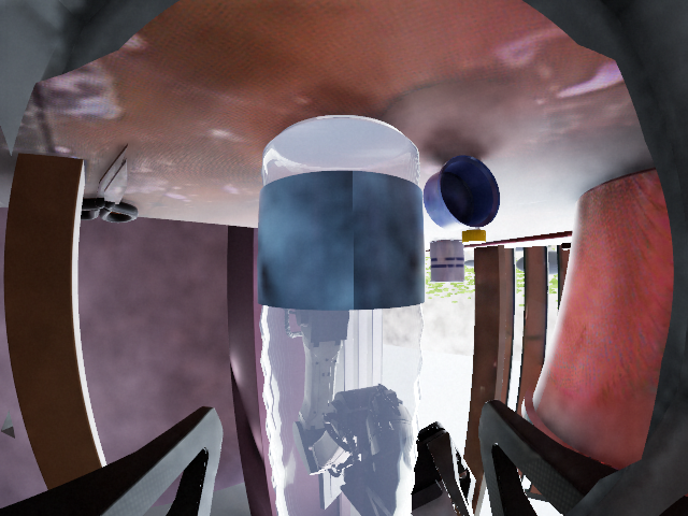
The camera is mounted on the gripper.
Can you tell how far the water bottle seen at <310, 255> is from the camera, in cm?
8.7 cm
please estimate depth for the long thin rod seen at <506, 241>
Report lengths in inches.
16.6 in
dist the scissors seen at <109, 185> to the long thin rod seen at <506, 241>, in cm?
47.4 cm
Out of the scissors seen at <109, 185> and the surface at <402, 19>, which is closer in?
the surface at <402, 19>
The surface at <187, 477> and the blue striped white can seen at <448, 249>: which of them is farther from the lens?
the blue striped white can seen at <448, 249>
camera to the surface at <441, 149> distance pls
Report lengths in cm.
12.2 cm
